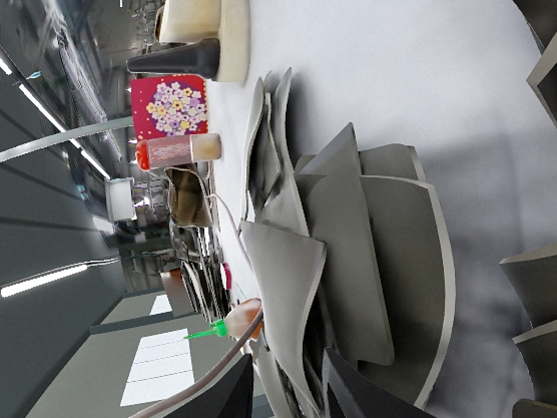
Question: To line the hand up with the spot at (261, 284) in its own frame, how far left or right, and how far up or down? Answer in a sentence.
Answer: Aligning the claw with the spot at (261, 284) in the gripper frame takes 2.0 centimetres left and 2.3 centimetres down.

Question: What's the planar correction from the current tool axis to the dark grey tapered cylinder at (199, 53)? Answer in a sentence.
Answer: To line the gripper up with the dark grey tapered cylinder at (199, 53) in its own frame, it should move 11.5 centimetres left and 23.3 centimetres up.

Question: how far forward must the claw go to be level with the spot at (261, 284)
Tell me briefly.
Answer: 12.0 centimetres forward.

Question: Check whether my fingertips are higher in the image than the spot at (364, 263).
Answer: No.

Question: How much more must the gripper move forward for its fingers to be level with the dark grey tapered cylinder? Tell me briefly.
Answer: About 27.3 centimetres, forward only.

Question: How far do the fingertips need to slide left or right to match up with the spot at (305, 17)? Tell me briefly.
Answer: Around 1.6 centimetres right.

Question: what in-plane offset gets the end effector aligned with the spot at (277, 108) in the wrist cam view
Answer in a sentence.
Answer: 0.7 centimetres left and 12.5 centimetres up should do it.

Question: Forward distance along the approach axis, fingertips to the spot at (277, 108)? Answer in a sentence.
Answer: It's 16.0 centimetres.

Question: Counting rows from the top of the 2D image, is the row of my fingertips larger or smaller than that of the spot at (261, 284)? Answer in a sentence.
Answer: The row number is larger for the fingertips.

